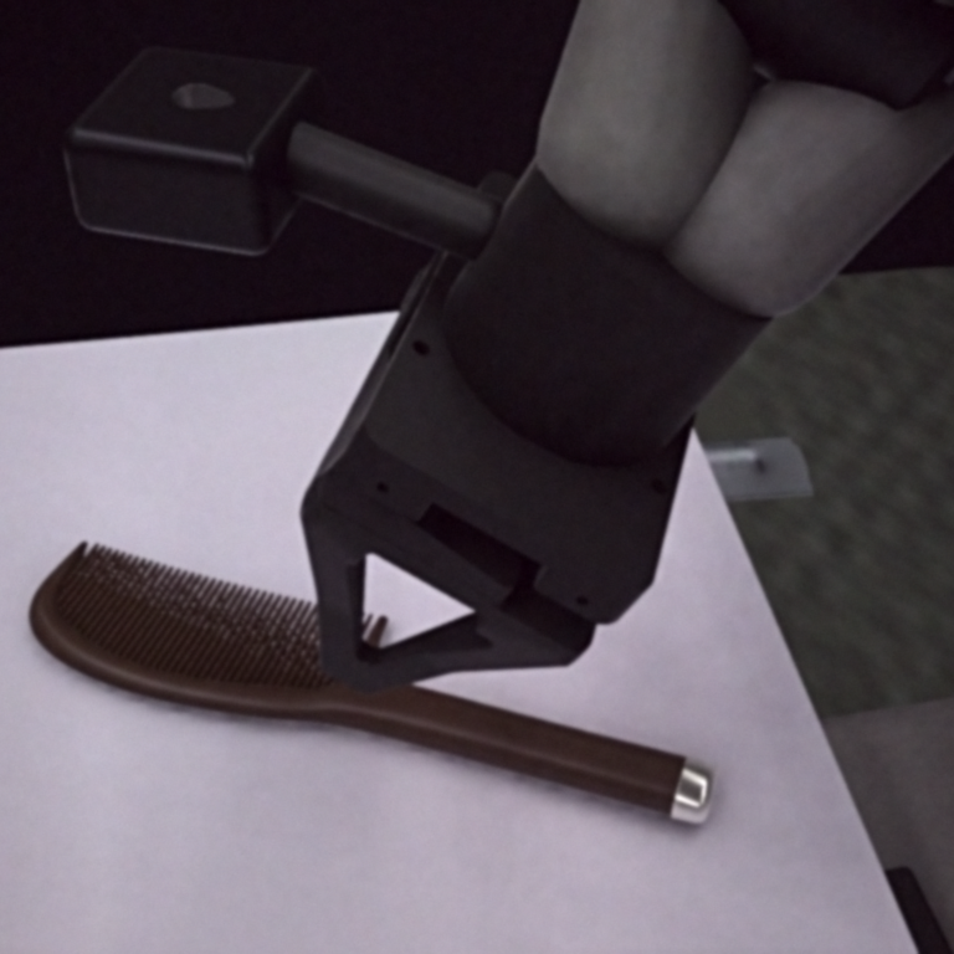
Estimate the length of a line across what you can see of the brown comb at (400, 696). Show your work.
Physical span: about 21.3 cm
Opposite edges: (33, 596), (715, 782)
Span in pixels = sqrt((715 - 33)^2 + (782 - 596)^2) = 707 px
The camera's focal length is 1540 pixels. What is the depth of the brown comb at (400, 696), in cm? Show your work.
Depth = focal length * physical span / span in pixels = 1540 * 21.3 / 707 = 46.4 cm
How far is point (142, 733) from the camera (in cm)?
44.4
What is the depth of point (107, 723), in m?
0.446
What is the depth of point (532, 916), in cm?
40.6
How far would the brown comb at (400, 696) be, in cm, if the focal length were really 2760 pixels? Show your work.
Depth = focal length * physical span / span in pixels = 2760 * 21.3 / 707 = 83.2 cm
